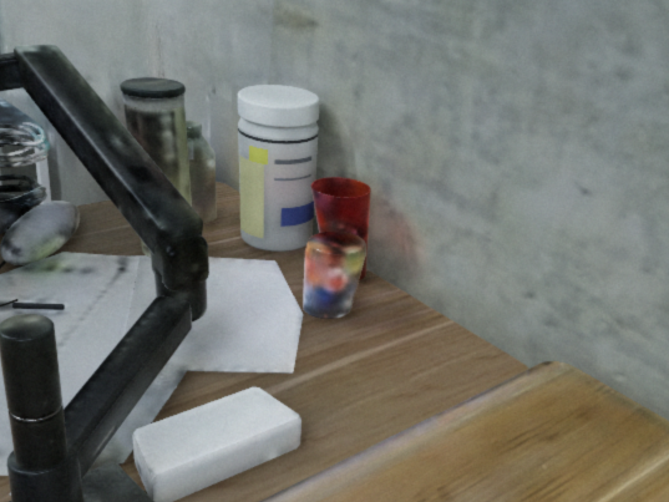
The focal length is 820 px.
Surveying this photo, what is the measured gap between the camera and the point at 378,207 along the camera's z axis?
1112 millimetres

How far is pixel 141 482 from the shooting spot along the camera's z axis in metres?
0.735

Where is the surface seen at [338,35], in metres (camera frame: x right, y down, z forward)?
(0.007, -0.287, 1.104)

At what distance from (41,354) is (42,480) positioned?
102 mm

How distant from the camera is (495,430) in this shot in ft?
2.500

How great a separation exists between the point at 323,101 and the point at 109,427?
62.6 centimetres

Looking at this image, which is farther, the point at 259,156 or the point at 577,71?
the point at 259,156

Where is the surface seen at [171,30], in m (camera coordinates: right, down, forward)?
(-0.275, -0.376, 1.452)

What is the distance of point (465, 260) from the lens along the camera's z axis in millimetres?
997

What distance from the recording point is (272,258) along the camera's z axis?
115.4cm

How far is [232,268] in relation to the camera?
1.114 metres

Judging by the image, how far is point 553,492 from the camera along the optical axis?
68.6 cm

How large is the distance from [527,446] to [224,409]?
286 millimetres

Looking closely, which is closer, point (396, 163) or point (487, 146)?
point (487, 146)

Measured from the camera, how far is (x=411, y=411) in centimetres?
84.9

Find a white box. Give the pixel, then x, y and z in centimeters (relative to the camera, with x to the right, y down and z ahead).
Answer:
(247,440), at (-7.7, 17.1, 74.1)

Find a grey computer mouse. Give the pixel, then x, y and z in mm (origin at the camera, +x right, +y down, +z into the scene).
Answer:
[57,218], at (-366, -42, 1144)

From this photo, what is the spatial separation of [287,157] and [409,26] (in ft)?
0.787

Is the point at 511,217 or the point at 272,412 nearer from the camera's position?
the point at 272,412
